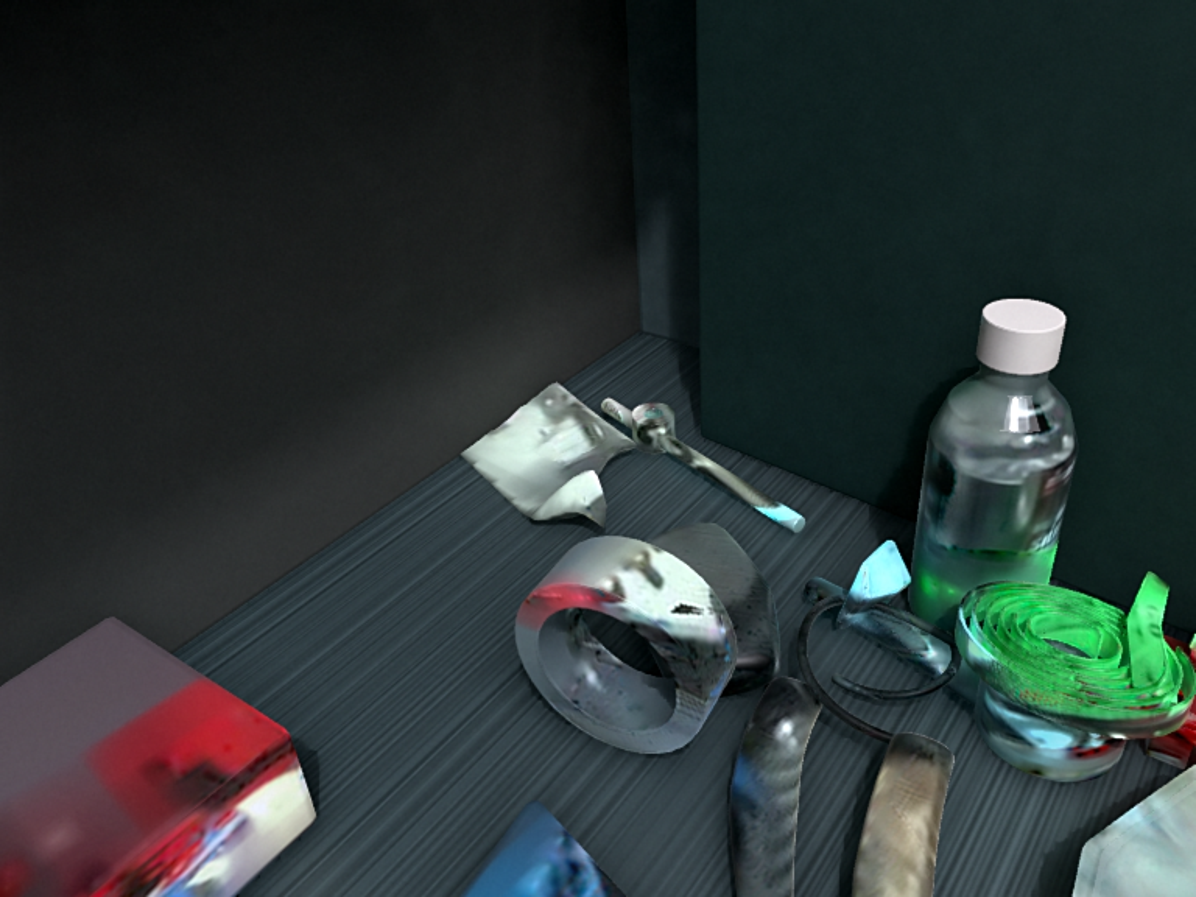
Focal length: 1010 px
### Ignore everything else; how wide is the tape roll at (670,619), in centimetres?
about 6.8 centimetres

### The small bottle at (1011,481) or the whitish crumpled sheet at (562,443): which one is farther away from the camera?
the whitish crumpled sheet

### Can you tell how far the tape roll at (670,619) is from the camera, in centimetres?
about 31.6 centimetres

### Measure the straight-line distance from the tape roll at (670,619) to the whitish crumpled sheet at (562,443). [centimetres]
about 21.8 centimetres

